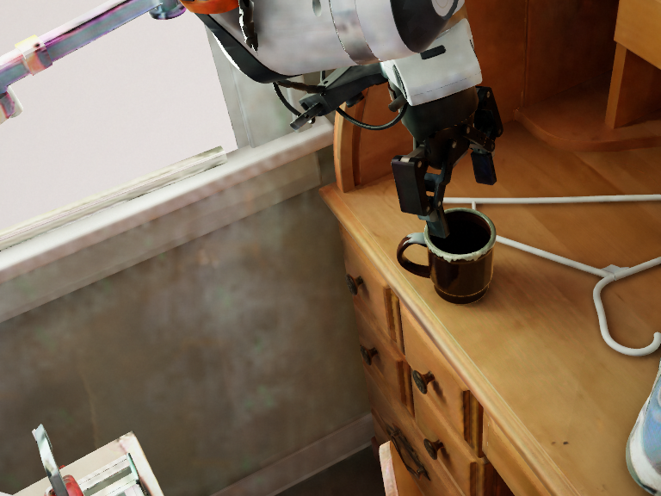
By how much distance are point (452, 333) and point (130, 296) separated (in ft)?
1.508

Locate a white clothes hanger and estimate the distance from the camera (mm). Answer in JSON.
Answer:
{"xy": [615, 273], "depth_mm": 873}

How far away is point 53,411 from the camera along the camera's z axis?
1141 millimetres

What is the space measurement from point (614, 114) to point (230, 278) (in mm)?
565

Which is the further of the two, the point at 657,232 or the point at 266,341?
the point at 266,341

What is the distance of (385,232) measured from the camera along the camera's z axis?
974mm

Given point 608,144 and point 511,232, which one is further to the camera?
point 608,144

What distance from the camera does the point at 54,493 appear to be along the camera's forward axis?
0.728 meters

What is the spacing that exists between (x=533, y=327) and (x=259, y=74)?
416 mm

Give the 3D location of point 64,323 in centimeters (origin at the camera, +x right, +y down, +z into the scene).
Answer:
(-35.4, 10.0, 104.9)

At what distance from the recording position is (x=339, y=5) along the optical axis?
55.8cm

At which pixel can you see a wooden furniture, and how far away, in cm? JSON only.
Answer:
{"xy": [399, 475], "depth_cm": 70.9}

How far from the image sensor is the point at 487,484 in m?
0.990

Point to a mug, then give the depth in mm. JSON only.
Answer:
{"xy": [462, 248], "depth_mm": 902}

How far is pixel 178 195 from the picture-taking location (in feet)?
3.122

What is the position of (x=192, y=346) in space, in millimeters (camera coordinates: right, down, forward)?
(-208, 148, 1190)

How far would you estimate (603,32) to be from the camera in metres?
1.060

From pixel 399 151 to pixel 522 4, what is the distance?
234 mm

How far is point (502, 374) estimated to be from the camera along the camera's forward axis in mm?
810

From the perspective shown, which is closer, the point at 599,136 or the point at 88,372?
the point at 599,136
